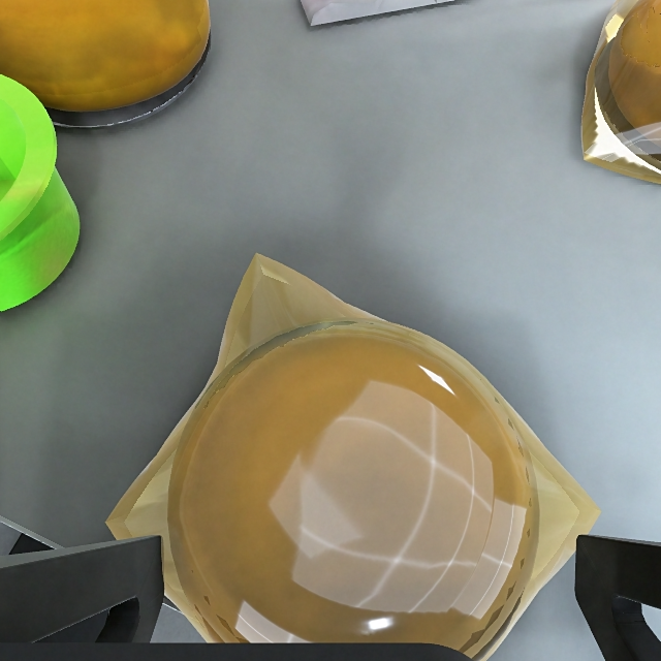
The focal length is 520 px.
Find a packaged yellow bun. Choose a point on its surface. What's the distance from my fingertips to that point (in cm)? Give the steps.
Where the fingertips would meet: at (369, 565), depth ≈ 11.3 cm
Packaged yellow bun: at (382, 512), depth ≈ 10.2 cm
Ahead = object depth − fingertip depth = 10.2 − 11.3 = -1.1 cm
Right of the fingertips ≈ 0.2 cm
Down from the fingertips ≈ -1.5 cm
Distance = √(ahead² + right² + down²) = √((-1.1)² + 0.2² + (-1.5)²) = 1.9 cm
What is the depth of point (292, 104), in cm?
19.8
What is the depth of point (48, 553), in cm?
7.6
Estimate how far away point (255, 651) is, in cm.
3.6
